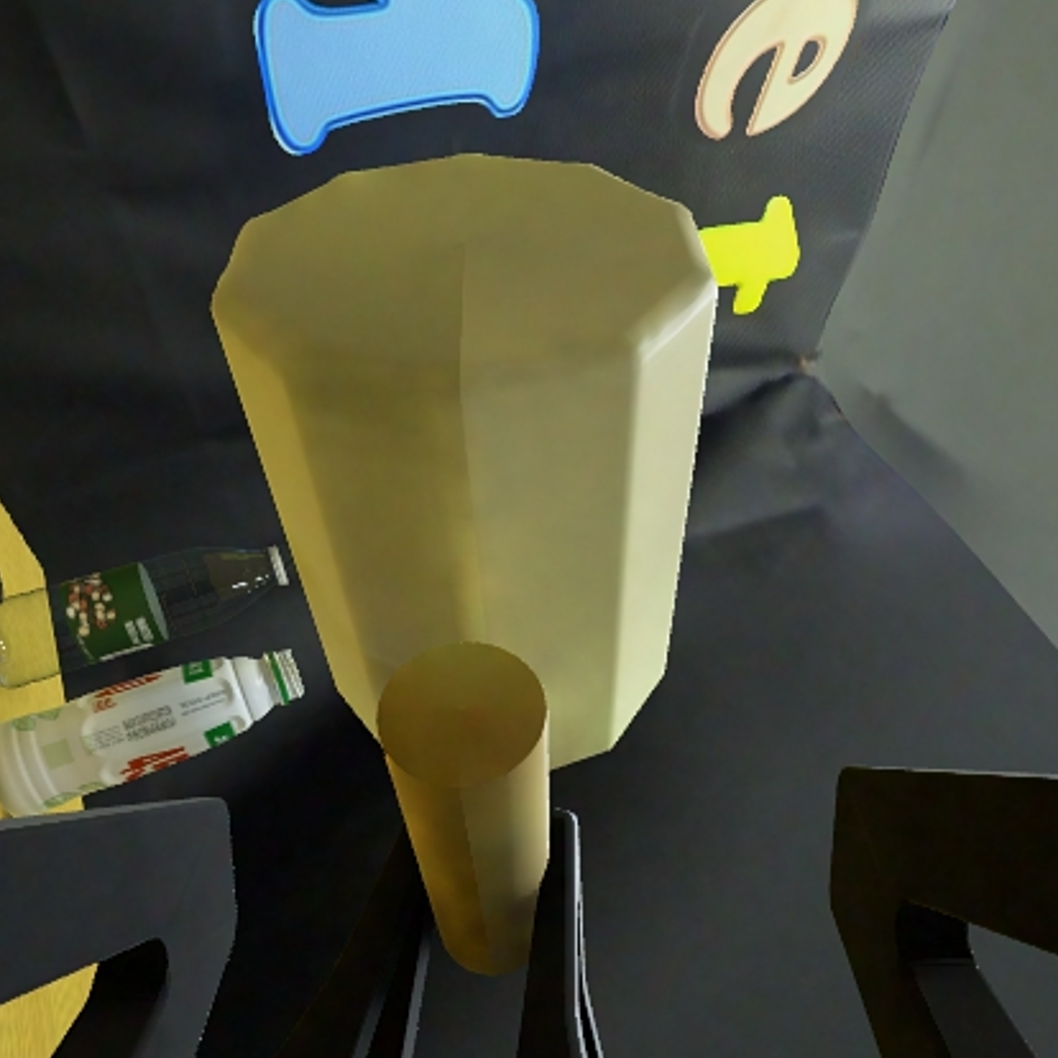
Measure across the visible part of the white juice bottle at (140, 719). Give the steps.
Real span ≈ 6.2 cm
Edge pixels: (129, 682), (156, 768)
Apparent span = √((156 − 129)² + (768 − 682)²) = 90 px
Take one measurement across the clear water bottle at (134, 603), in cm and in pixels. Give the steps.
Real span ≈ 6.2 cm
Edge pixels: (123, 564), (146, 646)
Apparent span = √((146 − 123)² + (646 − 564)²) = 85 px
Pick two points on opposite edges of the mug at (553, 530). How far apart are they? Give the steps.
Real span ≈ 8.0 cm
Edge pixels: (312, 611), (689, 485)
Apparent span = √((689 − 312)² + (611 − 485)²) = 397 px
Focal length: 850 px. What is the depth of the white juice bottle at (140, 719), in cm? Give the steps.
Distance = focal length × real span ÷ apparent span = 850 × 6.2 ÷ 90 = 58.6 cm
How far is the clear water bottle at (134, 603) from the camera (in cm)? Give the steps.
Distance = focal length × real span ÷ apparent span = 850 × 6.2 ÷ 85 = 62.0 cm
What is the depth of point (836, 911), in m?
0.080
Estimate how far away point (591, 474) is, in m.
0.132
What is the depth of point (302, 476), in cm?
13.8
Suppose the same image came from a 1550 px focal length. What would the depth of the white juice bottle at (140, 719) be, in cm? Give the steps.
Distance = focal length × real span ÷ apparent span = 1550 × 6.2 ÷ 90 = 106.8 cm
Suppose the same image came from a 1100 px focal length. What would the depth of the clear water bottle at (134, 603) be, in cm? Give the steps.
Distance = focal length × real span ÷ apparent span = 1100 × 6.2 ÷ 85 = 80.2 cm
